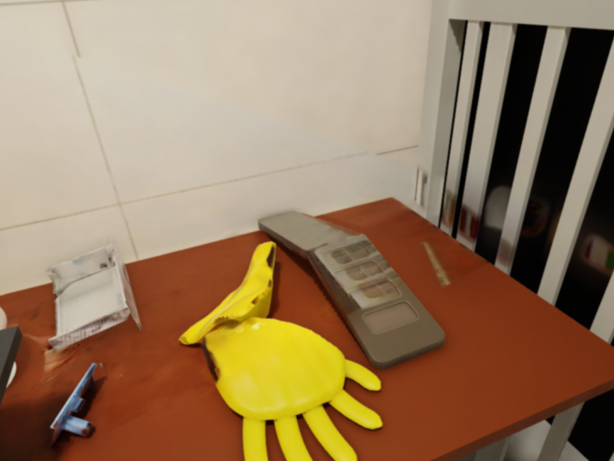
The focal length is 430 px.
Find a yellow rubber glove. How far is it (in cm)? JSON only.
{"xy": [266, 375], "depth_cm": 47.8}
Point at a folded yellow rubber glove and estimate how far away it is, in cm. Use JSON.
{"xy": [260, 270], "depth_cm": 60.9}
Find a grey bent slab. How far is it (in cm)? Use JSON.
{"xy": [339, 254], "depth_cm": 62.5}
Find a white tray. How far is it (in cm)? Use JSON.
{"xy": [98, 284], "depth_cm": 65.1}
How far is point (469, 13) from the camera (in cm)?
68.9
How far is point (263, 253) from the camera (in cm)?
64.8
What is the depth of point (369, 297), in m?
0.575
